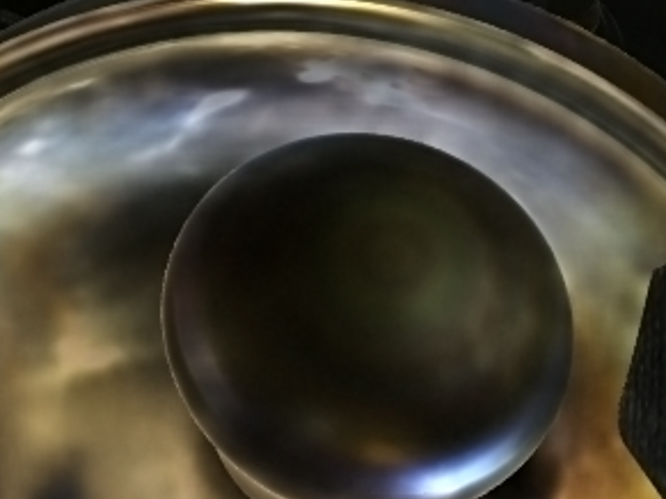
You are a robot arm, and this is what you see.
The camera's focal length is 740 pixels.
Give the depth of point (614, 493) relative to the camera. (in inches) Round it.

4

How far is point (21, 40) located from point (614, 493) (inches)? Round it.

7

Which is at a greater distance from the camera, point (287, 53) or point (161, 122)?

point (287, 53)

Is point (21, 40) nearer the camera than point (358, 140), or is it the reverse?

point (358, 140)

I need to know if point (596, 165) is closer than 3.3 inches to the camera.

No.

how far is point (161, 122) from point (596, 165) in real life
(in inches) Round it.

3

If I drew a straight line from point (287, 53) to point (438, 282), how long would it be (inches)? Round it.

4

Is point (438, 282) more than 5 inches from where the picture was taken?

No.

